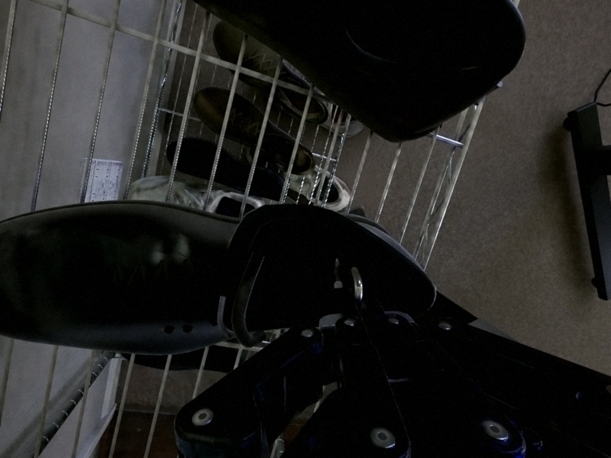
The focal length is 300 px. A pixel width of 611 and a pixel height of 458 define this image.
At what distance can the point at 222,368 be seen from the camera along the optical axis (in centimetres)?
68.3

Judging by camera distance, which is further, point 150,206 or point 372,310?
point 150,206

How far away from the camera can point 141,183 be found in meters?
0.583

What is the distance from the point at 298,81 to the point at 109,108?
13.18 inches

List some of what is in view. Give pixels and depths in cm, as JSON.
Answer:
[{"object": "wire shoe rack", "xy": [266, 78], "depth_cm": 23.9}, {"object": "metal hook", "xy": [355, 271], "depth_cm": 15.3}]

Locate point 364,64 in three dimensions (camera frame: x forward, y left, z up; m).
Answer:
(0.183, -0.037, 0.102)

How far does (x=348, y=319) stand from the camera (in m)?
0.123

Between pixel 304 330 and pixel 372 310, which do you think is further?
pixel 372 310

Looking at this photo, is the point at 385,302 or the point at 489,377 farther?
the point at 385,302

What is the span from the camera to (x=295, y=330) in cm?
11.7

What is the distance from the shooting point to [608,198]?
0.959 metres

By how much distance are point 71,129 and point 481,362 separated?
52.9cm

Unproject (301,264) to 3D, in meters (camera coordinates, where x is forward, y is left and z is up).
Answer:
(0.235, 0.004, -0.028)

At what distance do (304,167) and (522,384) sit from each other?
55.9cm

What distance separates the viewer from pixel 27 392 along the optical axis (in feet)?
1.466

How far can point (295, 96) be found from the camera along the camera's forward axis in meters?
0.618

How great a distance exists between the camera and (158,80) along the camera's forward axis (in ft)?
2.234

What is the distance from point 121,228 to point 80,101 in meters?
0.359
